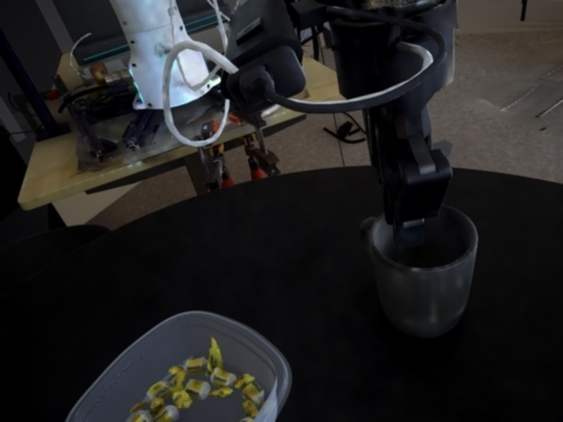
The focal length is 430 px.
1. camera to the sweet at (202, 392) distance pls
Around 404 millimetres
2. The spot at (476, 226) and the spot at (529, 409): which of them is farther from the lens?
The spot at (476, 226)
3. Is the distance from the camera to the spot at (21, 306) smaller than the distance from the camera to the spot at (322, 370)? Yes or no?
No
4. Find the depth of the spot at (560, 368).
Around 366 millimetres
